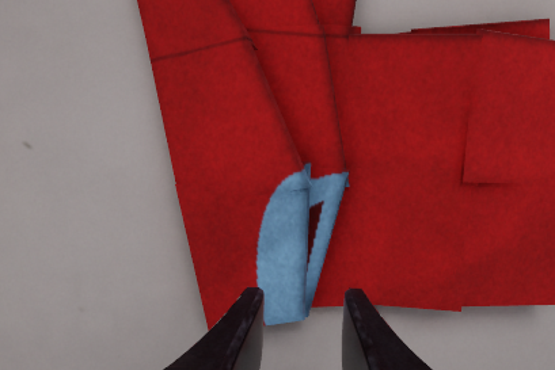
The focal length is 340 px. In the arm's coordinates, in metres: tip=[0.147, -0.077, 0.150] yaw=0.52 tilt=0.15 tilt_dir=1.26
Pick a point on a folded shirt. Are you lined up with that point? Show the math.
Folded shirt: at (486, 179)
Going straight down, the gripper lands at: (292, 239)
Gap right in the picture ≈ 0.106 m
Gap up in the picture ≈ 0.037 m
Picture right, in the arm's axes = (cos(yaw), sin(yaw)) = (cos(0.52), sin(0.52)) = (0.868, 0.497)
Picture up, in the arm's axes = (-sin(yaw), cos(yaw)) = (-0.497, 0.868)
Move = gap right * picture right + gap up * picture up = 0.106 * (0.868, 0.497) + 0.037 * (-0.497, 0.868) = (0.074, 0.085) m
Target = tip + move = (0.147, -0.077) + (0.074, 0.085) = (0.221, 0.008) m
Length of the move = sqrt(0.074^2 + 0.085^2) = 0.113 m
Lined up (within 0.02 m)? 0.113 >= 0.02, so no
